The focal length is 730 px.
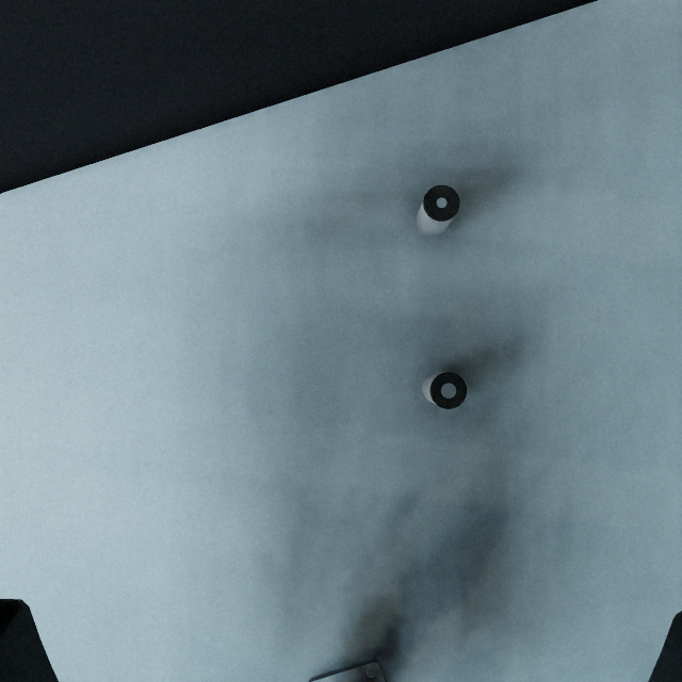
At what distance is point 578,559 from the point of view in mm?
169

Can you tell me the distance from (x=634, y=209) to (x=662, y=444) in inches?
2.18

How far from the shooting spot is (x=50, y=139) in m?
0.181

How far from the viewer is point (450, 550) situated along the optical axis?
0.170 metres

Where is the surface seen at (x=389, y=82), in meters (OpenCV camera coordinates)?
(0.012, -0.062, 0.174)

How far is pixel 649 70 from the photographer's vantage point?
172mm

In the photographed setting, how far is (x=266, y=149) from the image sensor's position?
0.570 ft

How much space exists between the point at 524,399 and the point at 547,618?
0.167 feet

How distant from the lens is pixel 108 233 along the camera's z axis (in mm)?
174

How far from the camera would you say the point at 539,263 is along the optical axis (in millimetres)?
172

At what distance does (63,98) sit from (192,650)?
0.138 metres

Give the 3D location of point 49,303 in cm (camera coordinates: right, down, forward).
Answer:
(-6.9, -0.9, 17.4)

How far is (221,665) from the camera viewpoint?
0.170 metres

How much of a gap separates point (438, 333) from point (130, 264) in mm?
75

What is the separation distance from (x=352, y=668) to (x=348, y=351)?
0.073 m

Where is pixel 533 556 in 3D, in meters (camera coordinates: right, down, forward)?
(0.045, 0.050, 0.170)

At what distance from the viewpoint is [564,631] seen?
6.65 inches

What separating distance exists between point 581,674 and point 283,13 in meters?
0.173
